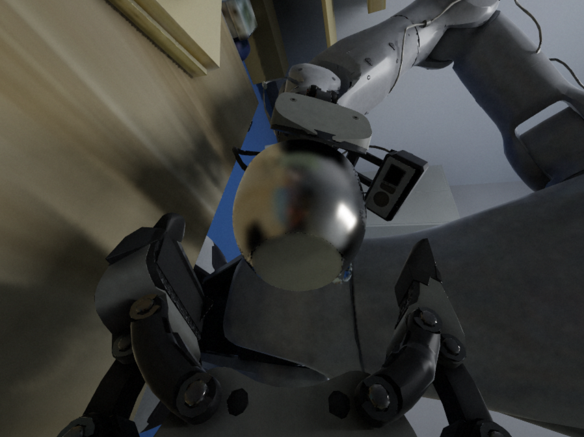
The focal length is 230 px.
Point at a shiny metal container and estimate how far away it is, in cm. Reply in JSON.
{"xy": [320, 206], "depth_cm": 10.0}
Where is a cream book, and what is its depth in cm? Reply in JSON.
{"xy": [170, 9], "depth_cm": 21.3}
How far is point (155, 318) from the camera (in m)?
0.07
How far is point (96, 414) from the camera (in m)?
0.06
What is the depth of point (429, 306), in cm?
8.8
